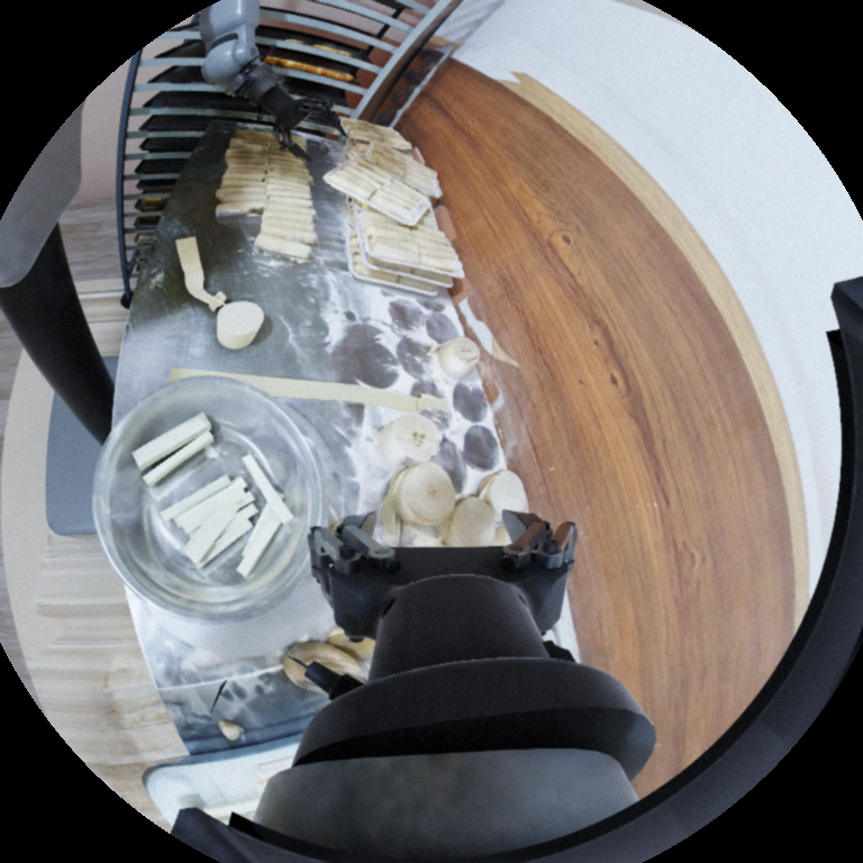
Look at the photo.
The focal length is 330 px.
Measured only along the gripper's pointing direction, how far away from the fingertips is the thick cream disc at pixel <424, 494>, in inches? 7.6 inches
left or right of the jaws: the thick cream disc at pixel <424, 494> left
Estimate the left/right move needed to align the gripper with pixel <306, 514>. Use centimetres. left 13.5 centimetres
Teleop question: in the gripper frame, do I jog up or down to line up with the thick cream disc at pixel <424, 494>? down
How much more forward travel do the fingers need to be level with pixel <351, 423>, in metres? 0.217 metres
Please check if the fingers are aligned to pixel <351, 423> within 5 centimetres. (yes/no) no
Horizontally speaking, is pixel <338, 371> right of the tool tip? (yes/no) no
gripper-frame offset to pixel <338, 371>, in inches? left 5.3 inches, then up 5.2 inches, then forward 9.4 inches
